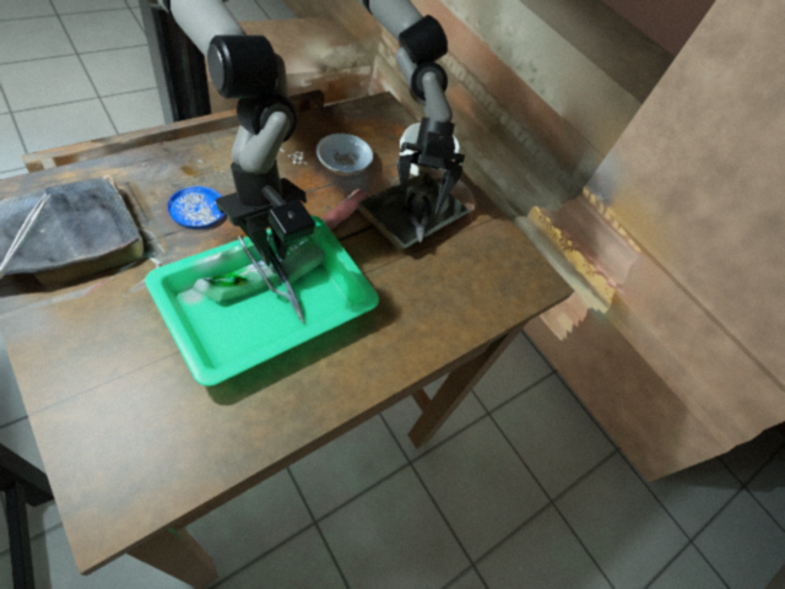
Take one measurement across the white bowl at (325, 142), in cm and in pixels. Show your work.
Actual span ≈ 10.0 cm
Edge pixels: (316, 154), (372, 154)
Span in the image = 372 - 316 = 56 px
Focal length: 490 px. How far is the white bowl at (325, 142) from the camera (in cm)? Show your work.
Distance from the camera = focal length × actual span / span in the image = 490 × 10.0 / 56 = 87.5 cm
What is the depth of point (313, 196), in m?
0.836
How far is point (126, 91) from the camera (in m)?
2.099
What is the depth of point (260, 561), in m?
1.254
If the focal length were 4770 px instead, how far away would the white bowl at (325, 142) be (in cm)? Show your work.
Distance from the camera = focal length × actual span / span in the image = 4770 × 10.0 / 56 = 851.8 cm
